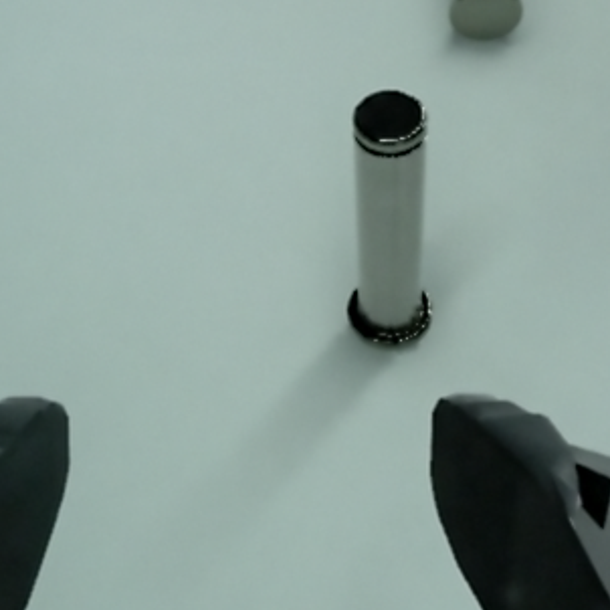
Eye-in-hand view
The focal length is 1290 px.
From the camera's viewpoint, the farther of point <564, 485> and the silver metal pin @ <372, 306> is the silver metal pin @ <372, 306>.
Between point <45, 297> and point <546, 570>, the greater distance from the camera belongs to point <45, 297>.
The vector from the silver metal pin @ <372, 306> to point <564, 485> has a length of 14 cm.
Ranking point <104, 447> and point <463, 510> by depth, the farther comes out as point <104, 447>.
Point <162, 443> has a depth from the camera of 24 cm.
